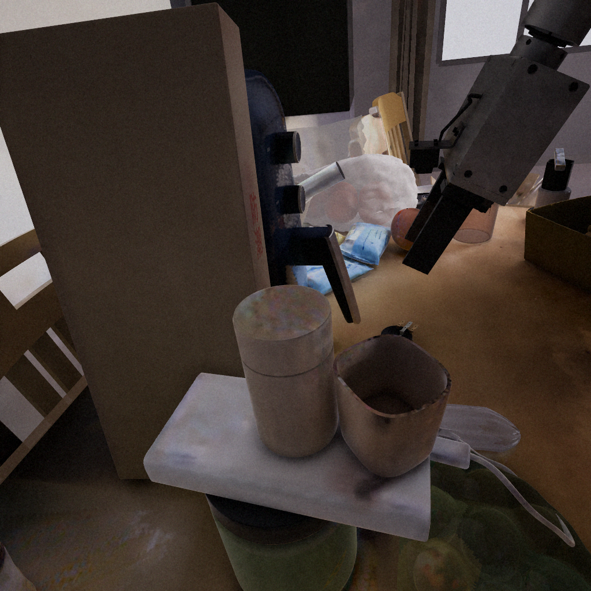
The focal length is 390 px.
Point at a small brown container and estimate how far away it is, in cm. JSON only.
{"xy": [379, 408], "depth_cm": 21.8}
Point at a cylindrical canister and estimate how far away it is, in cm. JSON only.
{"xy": [291, 417], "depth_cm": 18.7}
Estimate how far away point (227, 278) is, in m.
0.269
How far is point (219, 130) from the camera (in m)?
0.234
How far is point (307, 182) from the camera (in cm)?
64.7
